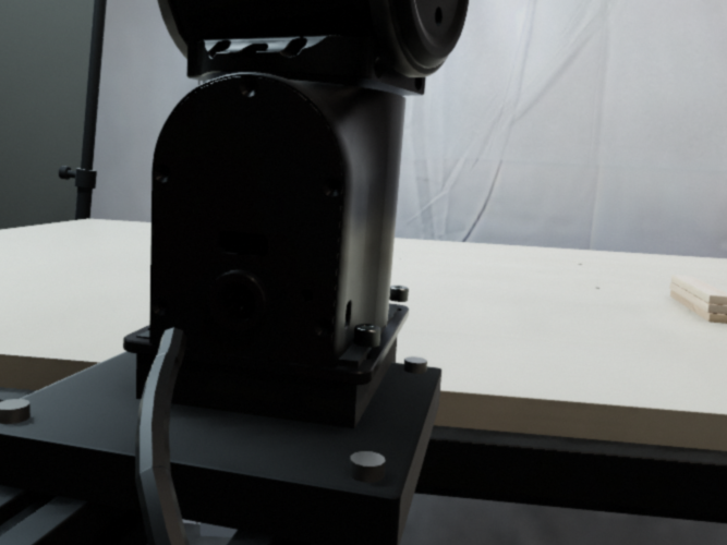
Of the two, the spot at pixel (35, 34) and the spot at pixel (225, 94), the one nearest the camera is the spot at pixel (225, 94).
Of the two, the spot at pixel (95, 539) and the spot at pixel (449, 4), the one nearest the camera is the spot at pixel (95, 539).
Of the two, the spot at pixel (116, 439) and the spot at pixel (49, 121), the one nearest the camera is the spot at pixel (116, 439).
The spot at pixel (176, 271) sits 0.19m from the camera.
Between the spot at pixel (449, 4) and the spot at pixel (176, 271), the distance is 0.12m.
